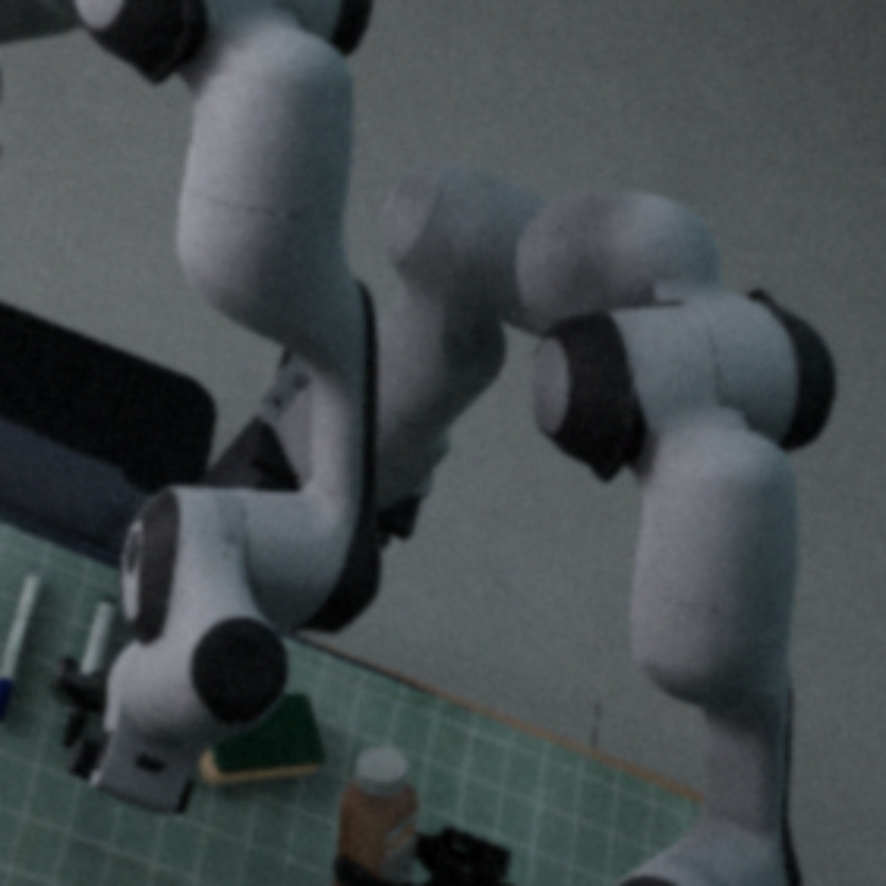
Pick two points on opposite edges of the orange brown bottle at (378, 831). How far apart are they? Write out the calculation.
Real size ≈ 6.2 cm
Opposite edges: (337, 827), (416, 835)
Apparent size = √((416 − 337)² + (835 − 827)²) = 79 px
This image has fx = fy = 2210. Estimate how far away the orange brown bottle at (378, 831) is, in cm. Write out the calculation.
Depth = focal length × real size / apparent size = 2210 × 6.2 / 79 = 173.4 cm
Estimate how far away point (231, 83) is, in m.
1.429
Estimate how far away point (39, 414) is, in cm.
269.8
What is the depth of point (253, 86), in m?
1.420
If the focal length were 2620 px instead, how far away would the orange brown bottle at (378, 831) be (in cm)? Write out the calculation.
Depth = focal length × real size / apparent size = 2620 × 6.2 / 79 = 205.6 cm
